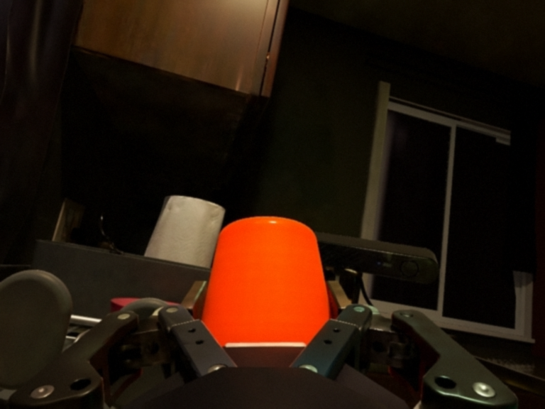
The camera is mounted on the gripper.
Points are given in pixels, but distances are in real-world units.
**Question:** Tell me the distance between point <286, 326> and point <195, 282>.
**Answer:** About 2.4 inches apart.

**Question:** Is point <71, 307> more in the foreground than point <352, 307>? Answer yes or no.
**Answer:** no

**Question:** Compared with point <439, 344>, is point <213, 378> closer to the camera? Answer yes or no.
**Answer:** yes

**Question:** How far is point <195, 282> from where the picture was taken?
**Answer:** 7.6 inches, roughly.

